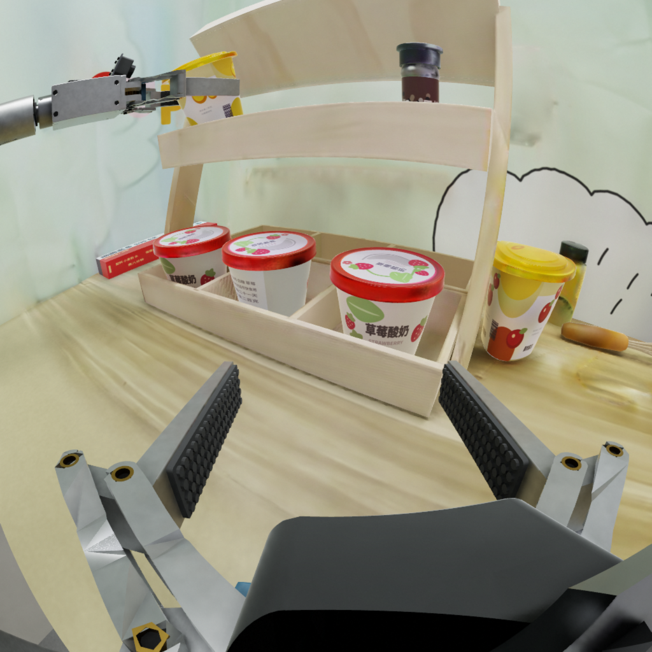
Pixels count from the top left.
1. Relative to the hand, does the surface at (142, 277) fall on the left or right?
left
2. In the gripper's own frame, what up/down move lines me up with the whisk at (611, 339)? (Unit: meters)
down: 0.036 m
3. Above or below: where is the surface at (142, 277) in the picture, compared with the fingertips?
above
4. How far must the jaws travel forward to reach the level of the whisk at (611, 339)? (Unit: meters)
0.139 m
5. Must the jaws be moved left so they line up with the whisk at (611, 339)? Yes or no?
no
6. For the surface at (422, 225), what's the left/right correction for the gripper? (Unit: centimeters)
right: 14.1 cm
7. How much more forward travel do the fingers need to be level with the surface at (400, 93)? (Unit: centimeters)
31.6 cm
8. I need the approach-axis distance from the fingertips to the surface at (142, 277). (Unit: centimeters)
24.9 cm
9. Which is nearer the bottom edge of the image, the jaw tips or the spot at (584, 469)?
the spot at (584, 469)
